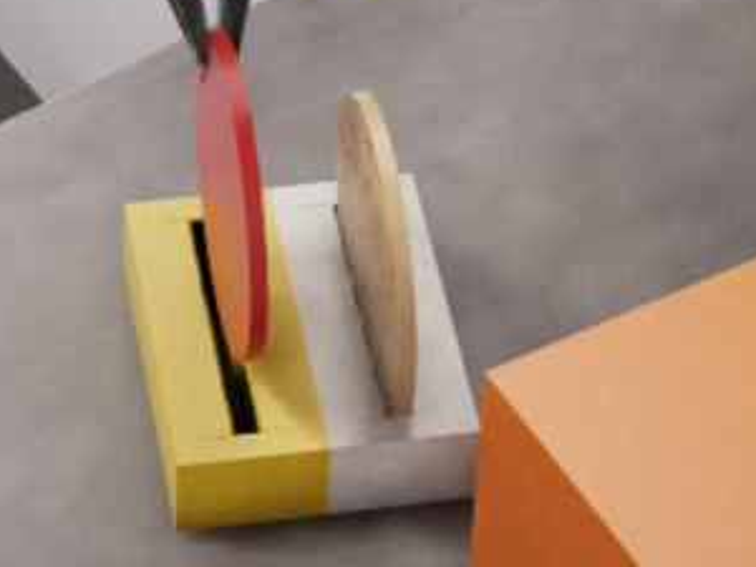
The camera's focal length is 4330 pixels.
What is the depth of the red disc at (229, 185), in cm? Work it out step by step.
True size ≈ 11.0 cm
Opposite edges: (214, 30), (248, 362)
Apparent size = √((248 - 214)² + (362 - 30)²) = 334 px
Depth = focal length × true size / apparent size = 4330 × 11.0 / 334 = 142.6 cm
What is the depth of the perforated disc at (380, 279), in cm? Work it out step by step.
True size ≈ 10.9 cm
Opposite edges: (354, 93), (400, 415)
Apparent size = √((400 - 354)² + (415 - 93)²) = 325 px
Depth = focal length × true size / apparent size = 4330 × 10.9 / 325 = 145.2 cm
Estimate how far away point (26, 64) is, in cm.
245.3
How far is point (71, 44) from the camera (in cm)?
235.5
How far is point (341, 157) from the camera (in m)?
1.508
